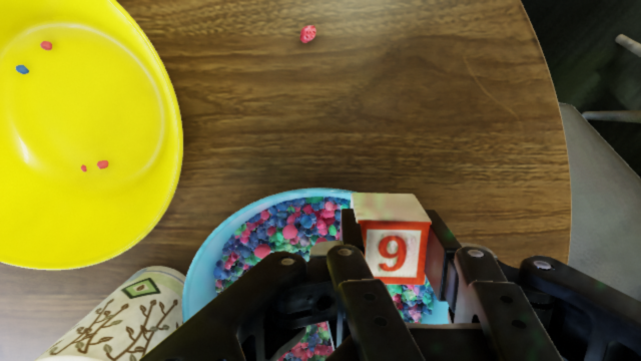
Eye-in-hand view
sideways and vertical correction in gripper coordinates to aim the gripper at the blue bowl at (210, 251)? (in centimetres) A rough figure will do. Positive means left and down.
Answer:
(10, 4)
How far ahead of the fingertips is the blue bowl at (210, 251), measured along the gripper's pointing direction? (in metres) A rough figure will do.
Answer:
0.06
